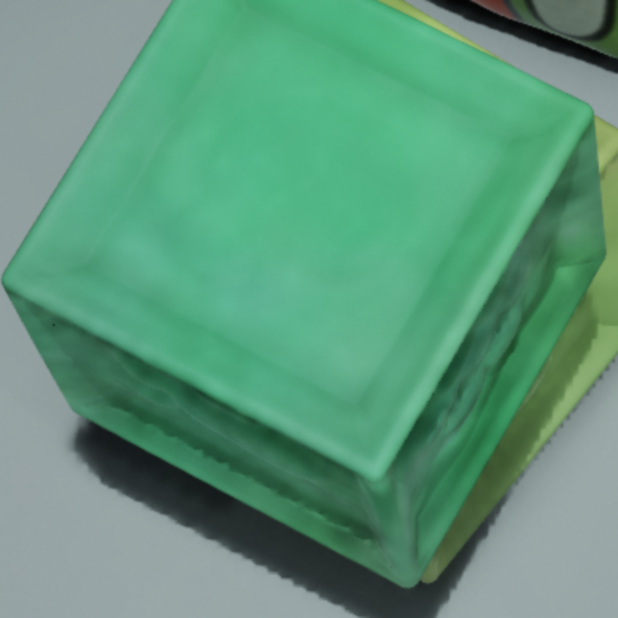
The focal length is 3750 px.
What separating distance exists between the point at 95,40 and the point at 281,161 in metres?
0.143

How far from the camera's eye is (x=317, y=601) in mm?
545

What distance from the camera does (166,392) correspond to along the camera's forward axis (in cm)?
47.8

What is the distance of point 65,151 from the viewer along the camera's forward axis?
0.588 m

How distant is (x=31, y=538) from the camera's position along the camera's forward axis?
555 mm

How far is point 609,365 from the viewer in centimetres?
55.9

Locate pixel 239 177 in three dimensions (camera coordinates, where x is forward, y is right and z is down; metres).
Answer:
(0.459, -0.008, -0.016)

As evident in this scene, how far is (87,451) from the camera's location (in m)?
0.561

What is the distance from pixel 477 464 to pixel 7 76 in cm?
13.5

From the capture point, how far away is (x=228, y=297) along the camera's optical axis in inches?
17.95

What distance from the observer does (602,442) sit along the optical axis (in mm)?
553

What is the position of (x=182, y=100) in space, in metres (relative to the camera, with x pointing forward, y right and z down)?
(0.465, -0.016, -0.026)

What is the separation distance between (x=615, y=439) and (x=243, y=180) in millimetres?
113

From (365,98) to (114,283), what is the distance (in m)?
0.039
